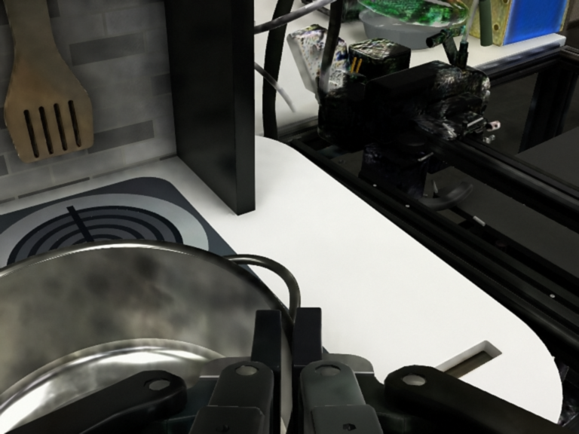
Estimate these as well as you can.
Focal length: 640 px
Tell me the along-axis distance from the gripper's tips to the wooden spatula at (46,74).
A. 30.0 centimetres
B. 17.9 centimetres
B
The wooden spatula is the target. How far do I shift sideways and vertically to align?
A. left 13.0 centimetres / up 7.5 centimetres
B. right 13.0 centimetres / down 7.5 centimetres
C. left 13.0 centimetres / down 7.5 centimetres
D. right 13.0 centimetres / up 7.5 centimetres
A
